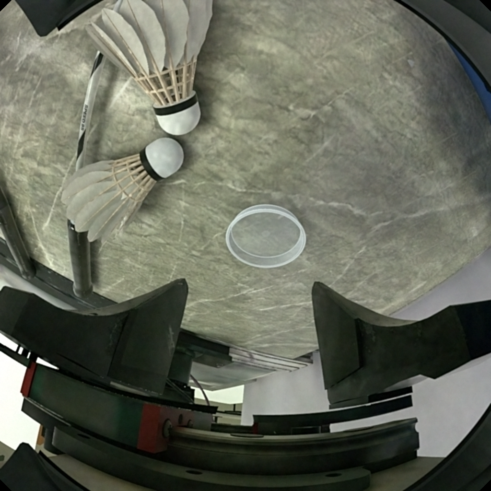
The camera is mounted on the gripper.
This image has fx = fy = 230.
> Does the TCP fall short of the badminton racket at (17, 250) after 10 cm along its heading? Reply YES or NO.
NO
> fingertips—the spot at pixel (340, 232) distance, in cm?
10.3 cm
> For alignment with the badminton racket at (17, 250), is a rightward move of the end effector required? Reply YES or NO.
NO
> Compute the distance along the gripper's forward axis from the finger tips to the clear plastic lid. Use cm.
6.3 cm
